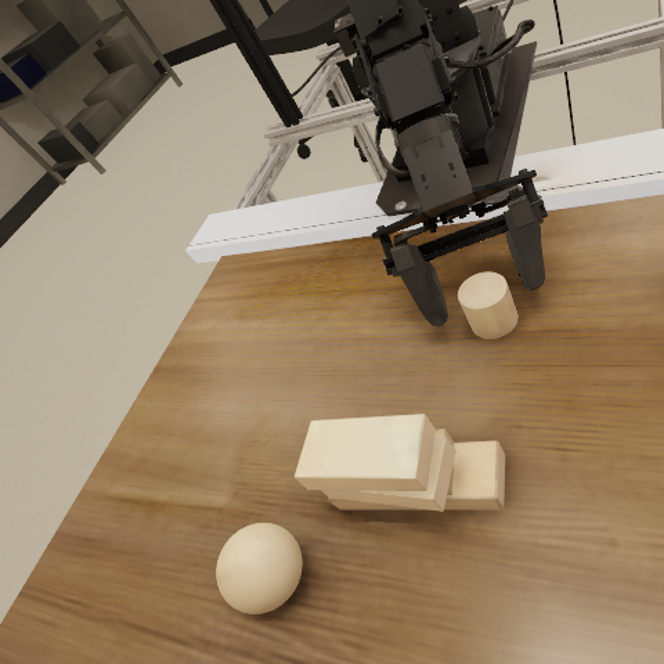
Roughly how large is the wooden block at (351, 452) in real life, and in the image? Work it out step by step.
Real size ≈ 6.2 cm
Opposite edges: (301, 452), (431, 452)
Size in pixels = 431 - 301 = 130 px
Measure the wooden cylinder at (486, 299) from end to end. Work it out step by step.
Real size ≈ 4.1 cm
Opposite edges: (475, 273), (502, 335)
Size in pixels = √((502 - 475)² + (335 - 273)²) = 68 px
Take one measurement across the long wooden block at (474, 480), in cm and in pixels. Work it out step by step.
Real size ≈ 3.3 cm
Opposite edges: (474, 441), (474, 510)
Size in pixels = 510 - 441 = 69 px
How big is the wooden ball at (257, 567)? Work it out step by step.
Real size ≈ 4.0 cm
Opposite edges: (221, 549), (295, 586)
Size in pixels = √((295 - 221)² + (586 - 549)²) = 83 px
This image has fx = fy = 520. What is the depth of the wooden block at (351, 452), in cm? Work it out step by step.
Distance = focal length × real size / size in pixels = 520 × 6.2 / 130 = 24.8 cm
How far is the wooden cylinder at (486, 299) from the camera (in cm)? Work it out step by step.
Distance = focal length × real size / size in pixels = 520 × 4.1 / 68 = 31.4 cm
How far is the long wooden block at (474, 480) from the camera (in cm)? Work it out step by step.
Distance = focal length × real size / size in pixels = 520 × 3.3 / 69 = 24.9 cm
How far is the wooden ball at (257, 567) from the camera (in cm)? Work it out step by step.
Distance = focal length × real size / size in pixels = 520 × 4.0 / 83 = 25.1 cm
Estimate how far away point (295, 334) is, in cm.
39.6
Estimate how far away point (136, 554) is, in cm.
32.4
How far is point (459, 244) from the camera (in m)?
0.311
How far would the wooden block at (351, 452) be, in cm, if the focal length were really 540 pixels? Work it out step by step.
Distance = focal length × real size / size in pixels = 540 × 6.2 / 130 = 25.8 cm
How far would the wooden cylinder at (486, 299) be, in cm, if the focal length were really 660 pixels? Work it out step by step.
Distance = focal length × real size / size in pixels = 660 × 4.1 / 68 = 39.8 cm
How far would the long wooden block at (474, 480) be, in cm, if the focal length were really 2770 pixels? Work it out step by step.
Distance = focal length × real size / size in pixels = 2770 × 3.3 / 69 = 132.5 cm
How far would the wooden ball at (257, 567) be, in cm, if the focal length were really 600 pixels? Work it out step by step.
Distance = focal length × real size / size in pixels = 600 × 4.0 / 83 = 28.9 cm
